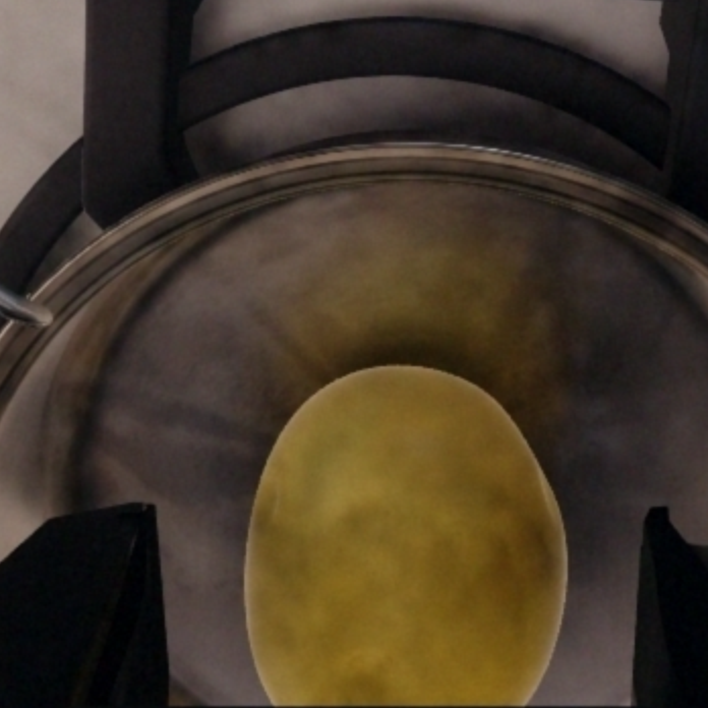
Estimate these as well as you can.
(1) Tell me how much farther the gripper must advance to line up with the spot at 660,479.
[A] 1.7 cm
[B] 5.3 cm
[C] 3.0 cm
Solution: C
(2) how far till the fingertips are even with the spot at 178,650
[A] 3.0 cm
[B] 1.6 cm
Solution: A
(3) Is the spot at 200,442 still farther away than 1.6 cm along the line the tool tip is pointing?
[A] No
[B] Yes
Solution: B
(4) Which way must you shift to be aligned with the spot at 200,442: left or right?
[A] right
[B] left
Solution: B
(5) By how much, and which way, is the spot at 178,650 off to the side of the gripper?
[A] right: 2.9 cm
[B] left: 2.9 cm
Solution: B
